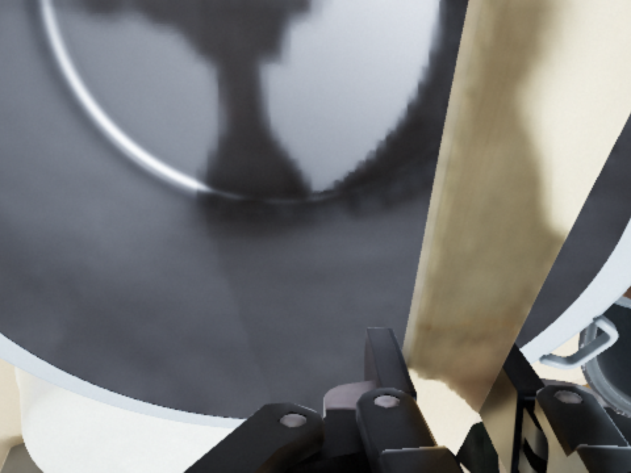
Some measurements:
In terms of depth, which comes first from the camera: the point at (x=454, y=143) or the point at (x=533, y=411)? -> The point at (x=454, y=143)
I need to know which of the point at (x=97, y=32) and the point at (x=287, y=446) is farther from the camera. -> The point at (x=97, y=32)
how much deeper in the frame is the point at (x=597, y=386) than the point at (x=514, y=322) -> 9.2 inches
how far away is the point at (x=92, y=339) from the camera in this shot -> 10.4 inches
